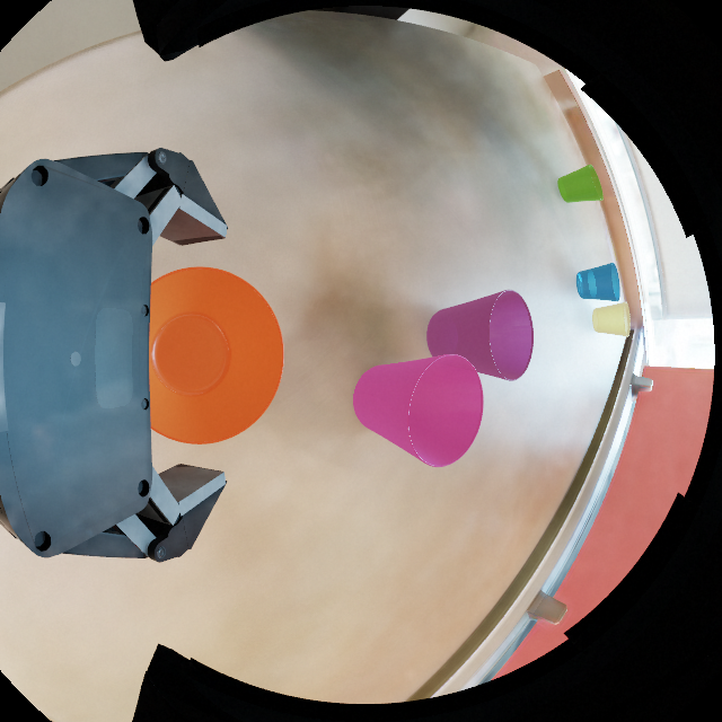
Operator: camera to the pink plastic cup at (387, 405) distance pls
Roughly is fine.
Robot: In this image, the depth of the pink plastic cup at (387, 405) is roughly 22 centimeters.
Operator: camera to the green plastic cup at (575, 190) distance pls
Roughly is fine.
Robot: In this image, the depth of the green plastic cup at (575, 190) is roughly 50 centimeters.
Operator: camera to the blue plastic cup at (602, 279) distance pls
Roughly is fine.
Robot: In this image, the depth of the blue plastic cup at (602, 279) is roughly 49 centimeters.
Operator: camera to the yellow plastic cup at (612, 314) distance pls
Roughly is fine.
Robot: In this image, the depth of the yellow plastic cup at (612, 314) is roughly 56 centimeters.
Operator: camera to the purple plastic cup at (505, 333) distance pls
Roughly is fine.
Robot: In this image, the depth of the purple plastic cup at (505, 333) is roughly 30 centimeters.
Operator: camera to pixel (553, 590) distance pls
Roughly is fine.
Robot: In this image, the depth of pixel (553, 590) is roughly 59 centimeters.
